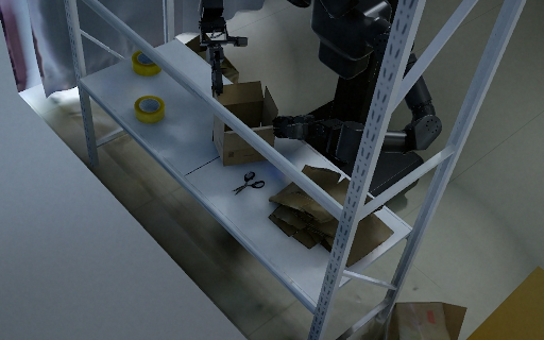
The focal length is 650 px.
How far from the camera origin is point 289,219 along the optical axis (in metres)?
2.241

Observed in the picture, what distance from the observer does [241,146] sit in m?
2.368

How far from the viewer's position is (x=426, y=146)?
2078 millimetres

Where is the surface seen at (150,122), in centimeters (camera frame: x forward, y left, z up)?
(254.2, 47.6, 18.5)

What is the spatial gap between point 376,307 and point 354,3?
3.878ft

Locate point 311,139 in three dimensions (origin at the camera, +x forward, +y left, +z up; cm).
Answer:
(298.7, -18.3, 13.9)

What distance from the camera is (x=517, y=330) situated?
6.177ft

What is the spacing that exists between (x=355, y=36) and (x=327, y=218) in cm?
62.7

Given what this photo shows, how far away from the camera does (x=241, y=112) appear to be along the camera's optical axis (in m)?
2.451

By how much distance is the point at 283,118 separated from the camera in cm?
225.1

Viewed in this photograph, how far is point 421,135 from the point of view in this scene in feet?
6.803

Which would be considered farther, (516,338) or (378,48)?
(378,48)

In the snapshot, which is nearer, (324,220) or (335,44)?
(324,220)

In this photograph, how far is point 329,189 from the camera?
2.265m

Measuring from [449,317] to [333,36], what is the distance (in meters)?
1.145

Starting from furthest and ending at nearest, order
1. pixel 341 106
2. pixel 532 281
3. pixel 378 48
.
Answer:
pixel 341 106 > pixel 378 48 > pixel 532 281

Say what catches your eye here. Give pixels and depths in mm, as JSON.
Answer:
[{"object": "flattened cardboard box", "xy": [283, 213], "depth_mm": 2264}, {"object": "yellow tape roll", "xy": [147, 103], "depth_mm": 2594}]

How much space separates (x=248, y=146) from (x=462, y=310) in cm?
103.0
